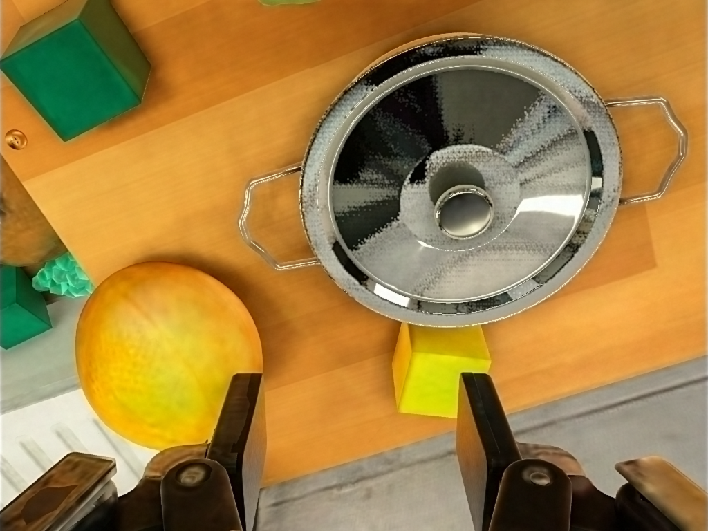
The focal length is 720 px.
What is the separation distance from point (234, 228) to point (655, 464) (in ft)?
0.576

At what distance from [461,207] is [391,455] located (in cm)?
15.1

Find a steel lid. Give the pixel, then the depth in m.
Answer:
[387, 180], 0.218 m

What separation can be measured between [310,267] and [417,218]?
0.062 metres

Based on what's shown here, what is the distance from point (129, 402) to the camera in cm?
23.1

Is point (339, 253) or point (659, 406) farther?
point (659, 406)

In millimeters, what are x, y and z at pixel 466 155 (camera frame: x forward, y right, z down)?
(213, 33, -33)

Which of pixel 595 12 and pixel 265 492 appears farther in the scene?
pixel 265 492

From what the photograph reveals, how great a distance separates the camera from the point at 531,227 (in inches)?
8.98

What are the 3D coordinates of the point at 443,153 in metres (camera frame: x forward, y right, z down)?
(0.213, 0.027, -0.033)

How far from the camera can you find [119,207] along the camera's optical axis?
0.256 meters

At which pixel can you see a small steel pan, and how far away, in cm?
(635,100), 21.5 cm

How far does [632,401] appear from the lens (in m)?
0.295

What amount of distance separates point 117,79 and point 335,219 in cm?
7.7

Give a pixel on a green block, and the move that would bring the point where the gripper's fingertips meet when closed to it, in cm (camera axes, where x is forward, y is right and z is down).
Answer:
(75, 50), offset (2.7, -8.0, -9.3)

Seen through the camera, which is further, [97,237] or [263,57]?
[97,237]

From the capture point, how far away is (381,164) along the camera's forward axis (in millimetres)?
216

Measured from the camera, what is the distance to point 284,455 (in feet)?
1.062

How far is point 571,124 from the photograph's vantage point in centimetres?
21.2

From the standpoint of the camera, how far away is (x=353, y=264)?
0.236m
